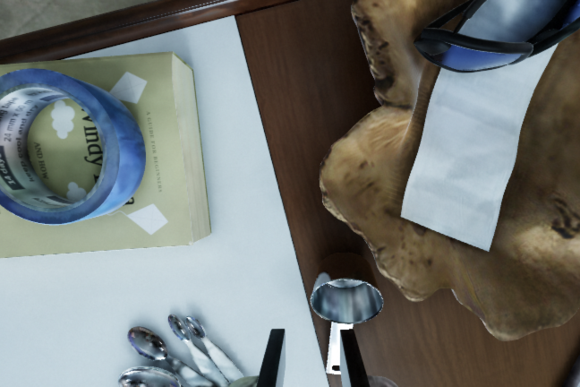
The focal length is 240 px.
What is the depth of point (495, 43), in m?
0.15
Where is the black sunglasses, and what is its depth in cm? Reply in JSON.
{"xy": [436, 46], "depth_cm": 15.9}
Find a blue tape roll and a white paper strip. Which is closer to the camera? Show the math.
Blue tape roll: pixel (16, 185), depth ≈ 15.7 cm
White paper strip: pixel (481, 120), depth ≈ 19.1 cm
Depths: 15.7 < 19.1
Closer to the camera: blue tape roll
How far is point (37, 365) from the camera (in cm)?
22.2
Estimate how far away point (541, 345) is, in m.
0.22
